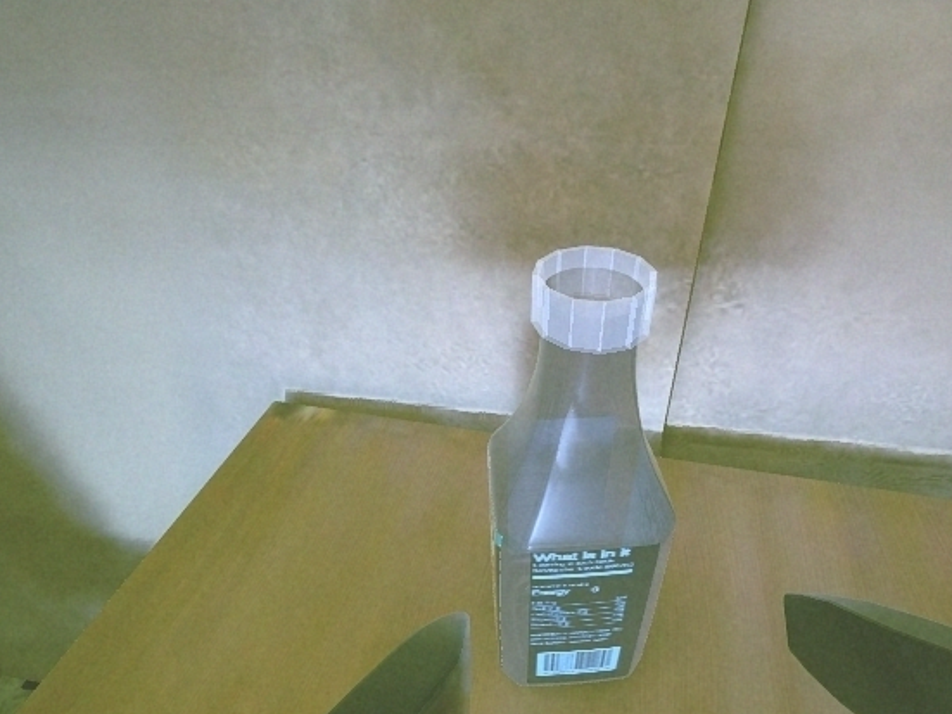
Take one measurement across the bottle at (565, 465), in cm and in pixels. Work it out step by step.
Actual size ≈ 6.1 cm
Endpoints: (489, 469), (656, 462)
Size in pixels = √((656 − 489)² + (469 − 462)²) = 167 px
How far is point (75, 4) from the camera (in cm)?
29.8
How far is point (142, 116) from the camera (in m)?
0.326
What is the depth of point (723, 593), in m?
0.289
